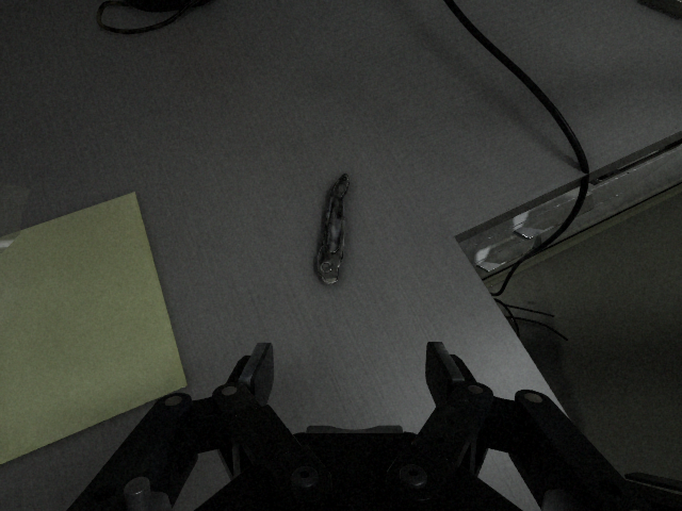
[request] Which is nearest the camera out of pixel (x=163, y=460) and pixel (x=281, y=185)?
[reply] Pixel (x=163, y=460) sits closer.
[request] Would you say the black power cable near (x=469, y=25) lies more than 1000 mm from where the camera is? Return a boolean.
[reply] false
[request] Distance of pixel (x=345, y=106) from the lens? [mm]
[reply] I'd say 440 mm.
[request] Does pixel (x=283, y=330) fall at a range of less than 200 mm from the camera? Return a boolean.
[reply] false
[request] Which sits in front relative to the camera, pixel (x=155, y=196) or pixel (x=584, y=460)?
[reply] Pixel (x=584, y=460) is nearer.
